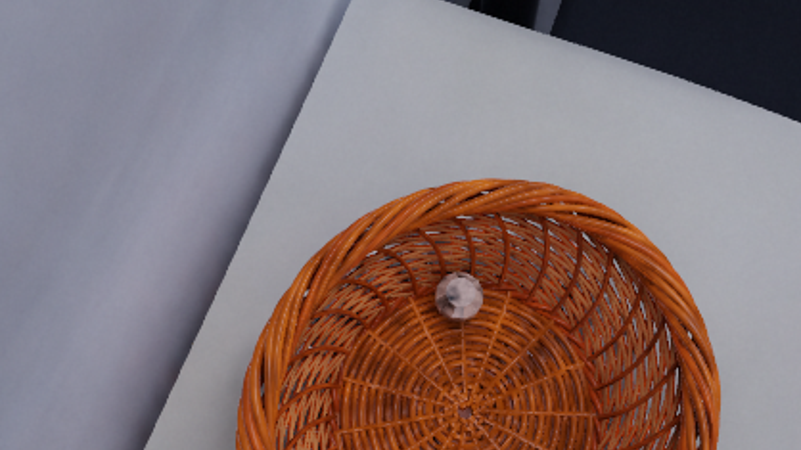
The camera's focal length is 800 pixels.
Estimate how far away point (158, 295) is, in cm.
49.6
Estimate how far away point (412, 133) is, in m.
0.602
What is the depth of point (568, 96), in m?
0.623
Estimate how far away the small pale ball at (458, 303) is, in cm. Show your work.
Physical span: about 3.2 cm
Opposite edges: (458, 271), (458, 321)
Apparent span = 321 - 271 = 50 px
Distance = focal length * physical span / apparent span = 800 * 3.2 / 50 = 51.2 cm
